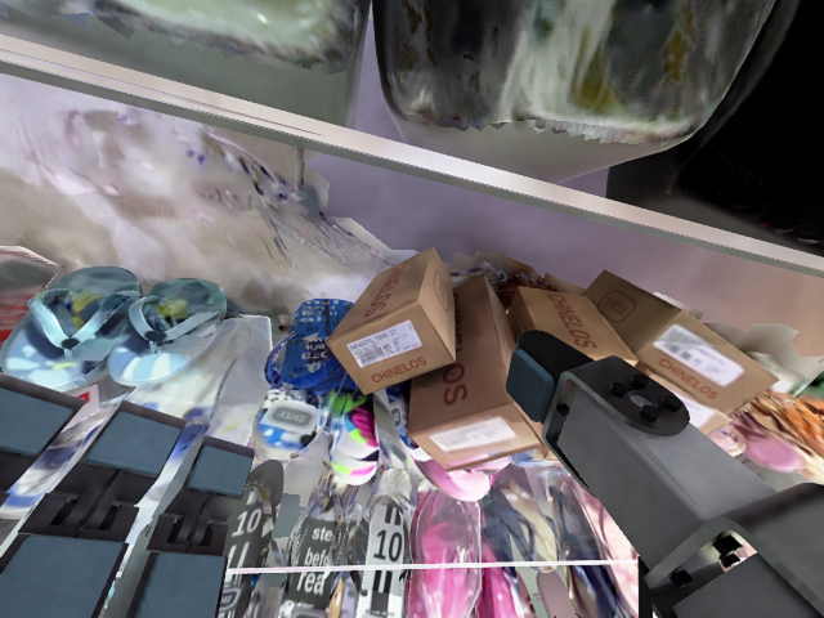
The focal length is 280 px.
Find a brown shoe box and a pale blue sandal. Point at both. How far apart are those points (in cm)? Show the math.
Brown shoe box: pixel (388, 345), depth ≈ 24.3 cm
Pale blue sandal: pixel (177, 314), depth ≈ 28.7 cm
Difference across the image ≈ 21.8 cm
Depth difference = 28.7 − 24.3 = 4.4 cm
Straight-line distance = √(difference across the image² + depth difference²) = √(21.8² + 4.4²) = 22.2 cm
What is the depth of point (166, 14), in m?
0.114
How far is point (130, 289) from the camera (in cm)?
28.1
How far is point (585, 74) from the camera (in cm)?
12.9
